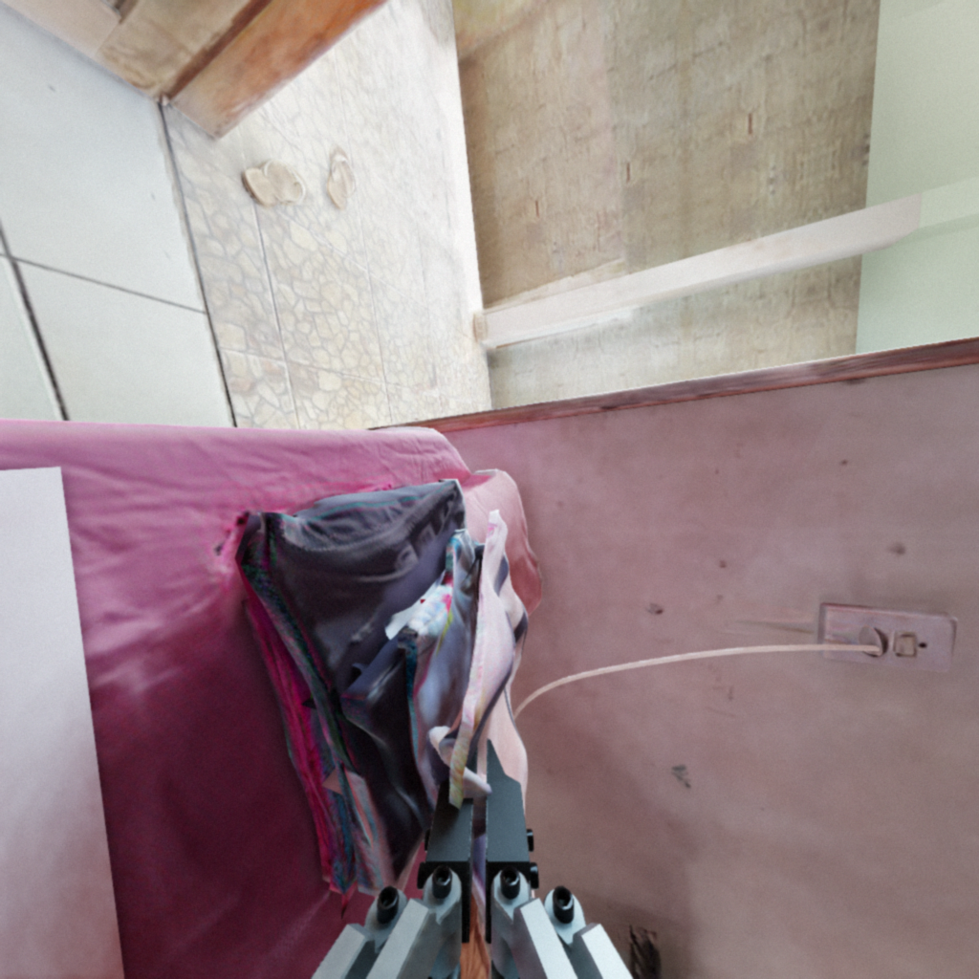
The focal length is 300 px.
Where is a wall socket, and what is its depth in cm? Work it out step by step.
Location: (898, 639)
Edge pixels: (882, 664), (889, 608)
Apparent size = √((889 - 882)² + (664 - 608)²) = 56 px
Real size ≈ 7.5 cm
Distance from the camera = focal length · real size / apparent size = 300 · 7.5 / 56 = 40.2 cm
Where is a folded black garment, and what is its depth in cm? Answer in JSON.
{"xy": [385, 711], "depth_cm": 14.8}
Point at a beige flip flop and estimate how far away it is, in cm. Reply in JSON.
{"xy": [288, 185], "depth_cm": 90.9}
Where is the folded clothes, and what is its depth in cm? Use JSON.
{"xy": [356, 572], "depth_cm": 16.4}
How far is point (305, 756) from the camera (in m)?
0.181
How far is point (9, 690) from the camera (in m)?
0.100
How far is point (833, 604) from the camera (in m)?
0.399
